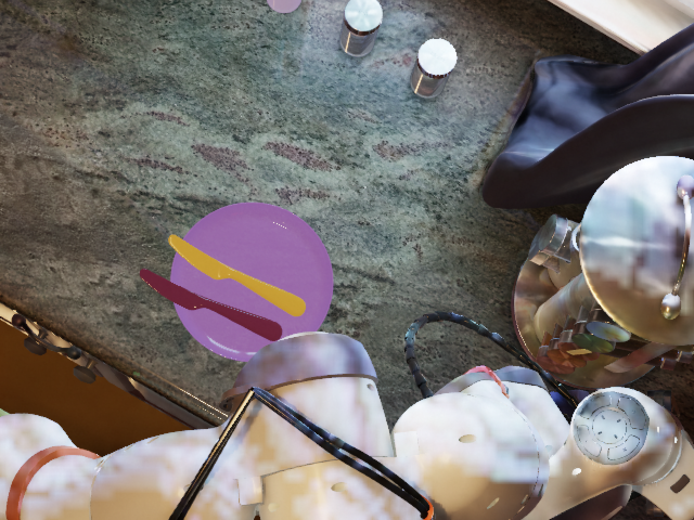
A straight line from the spice jar located at (422, 80) to the yellow plastic knife located at (294, 306) would be 0.3 m long.
Comparing the spot at pixel (331, 494) with the spice jar located at (422, 80), the object at greater depth is the spice jar located at (422, 80).
The camera sees the yellow plastic knife located at (294, 306) at a depth of 1.7 m.
The distance from the camera to the maroon plastic knife located at (257, 327) is 1.7 m.
